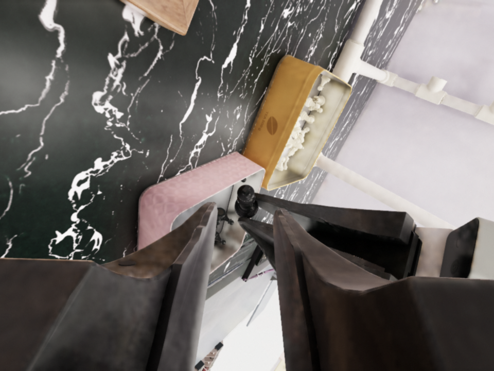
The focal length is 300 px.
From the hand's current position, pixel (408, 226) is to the right.
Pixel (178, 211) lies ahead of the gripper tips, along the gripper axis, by 7.7 cm.
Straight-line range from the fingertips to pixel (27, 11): 15.8 cm.
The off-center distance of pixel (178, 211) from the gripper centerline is 6.9 cm left.
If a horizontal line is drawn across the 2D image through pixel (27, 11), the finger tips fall below it.
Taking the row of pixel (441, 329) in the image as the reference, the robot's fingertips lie above it.
